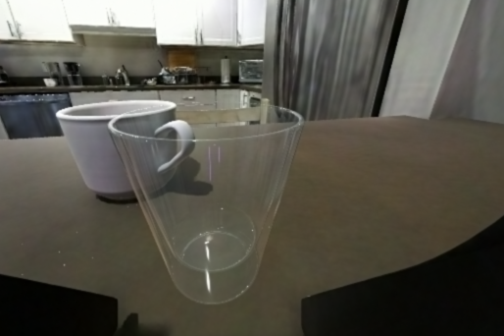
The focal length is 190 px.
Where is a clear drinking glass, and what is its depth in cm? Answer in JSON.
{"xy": [217, 159], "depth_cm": 5.0}
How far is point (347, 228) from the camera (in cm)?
13.4
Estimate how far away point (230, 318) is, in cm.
8.5
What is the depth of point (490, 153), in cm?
25.6
